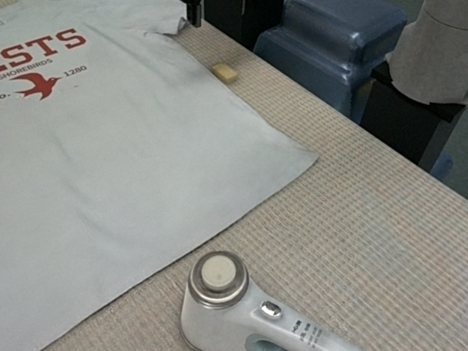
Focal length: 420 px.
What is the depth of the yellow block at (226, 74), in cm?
77.0
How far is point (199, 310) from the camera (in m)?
0.381
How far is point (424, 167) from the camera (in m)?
0.880
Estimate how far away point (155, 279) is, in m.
0.479
